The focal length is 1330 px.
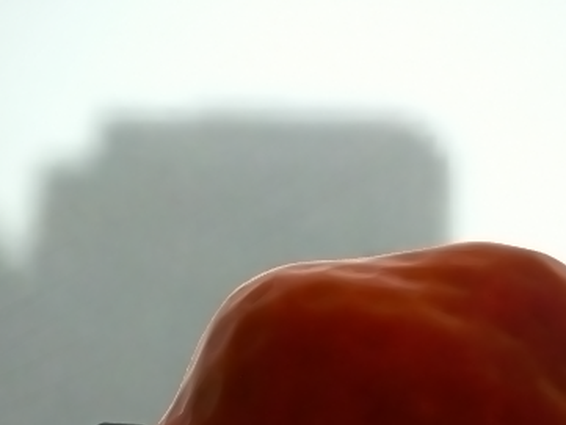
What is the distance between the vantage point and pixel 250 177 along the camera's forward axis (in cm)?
24.7

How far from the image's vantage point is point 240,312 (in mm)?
96

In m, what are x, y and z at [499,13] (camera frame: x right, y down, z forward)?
(0.040, -0.037, 0.244)

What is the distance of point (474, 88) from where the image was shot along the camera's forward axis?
24.3cm

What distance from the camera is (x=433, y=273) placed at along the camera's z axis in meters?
0.097

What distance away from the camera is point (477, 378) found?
0.086 metres

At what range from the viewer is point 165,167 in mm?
250

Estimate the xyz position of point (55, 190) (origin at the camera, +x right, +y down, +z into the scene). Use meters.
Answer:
(-0.044, -0.004, 0.253)

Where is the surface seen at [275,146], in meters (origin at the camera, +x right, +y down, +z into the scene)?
(-0.001, -0.012, 0.247)

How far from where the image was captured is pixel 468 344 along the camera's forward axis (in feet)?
0.290

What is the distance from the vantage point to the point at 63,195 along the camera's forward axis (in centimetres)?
25.2

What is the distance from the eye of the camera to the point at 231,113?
0.250 m
